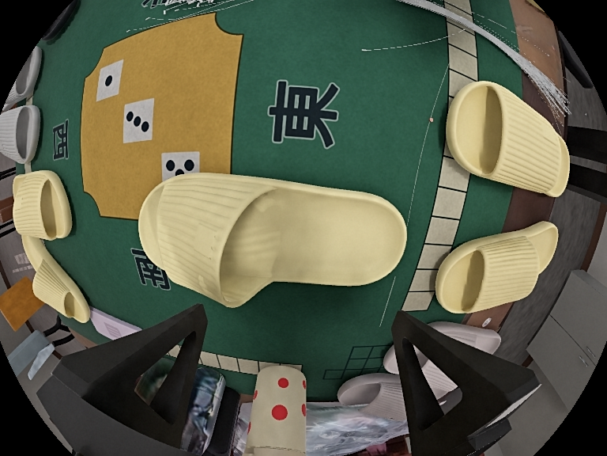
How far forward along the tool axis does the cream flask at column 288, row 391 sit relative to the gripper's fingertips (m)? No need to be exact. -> 0.06m more.
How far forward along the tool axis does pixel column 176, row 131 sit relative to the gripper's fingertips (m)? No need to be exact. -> 0.11m more.
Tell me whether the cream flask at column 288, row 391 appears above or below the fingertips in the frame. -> In the frame, the cream flask at column 288, row 391 is below the fingertips.
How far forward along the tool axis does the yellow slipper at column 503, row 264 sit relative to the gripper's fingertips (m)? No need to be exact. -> 0.06m more.
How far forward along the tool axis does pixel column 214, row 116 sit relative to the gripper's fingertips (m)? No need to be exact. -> 0.11m more.
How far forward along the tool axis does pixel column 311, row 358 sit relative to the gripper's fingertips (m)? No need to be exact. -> 0.11m more.
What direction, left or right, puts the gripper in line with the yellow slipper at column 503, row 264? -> Right, judging by the image.
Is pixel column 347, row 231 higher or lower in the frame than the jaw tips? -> In the frame, pixel column 347, row 231 appears higher than the jaw tips.
